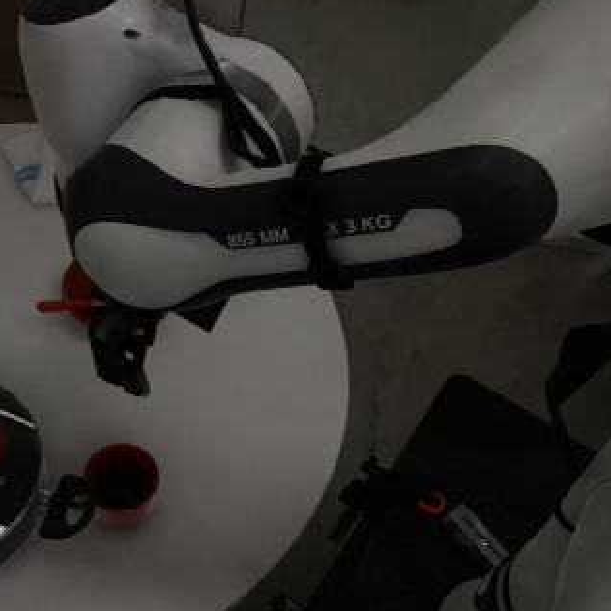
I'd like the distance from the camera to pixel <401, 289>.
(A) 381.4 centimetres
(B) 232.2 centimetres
B
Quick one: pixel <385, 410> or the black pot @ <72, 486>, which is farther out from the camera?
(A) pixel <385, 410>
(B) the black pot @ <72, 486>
A
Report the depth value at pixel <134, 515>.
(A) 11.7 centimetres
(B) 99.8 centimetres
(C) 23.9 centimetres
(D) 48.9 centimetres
B
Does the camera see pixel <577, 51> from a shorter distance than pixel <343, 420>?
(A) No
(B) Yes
B
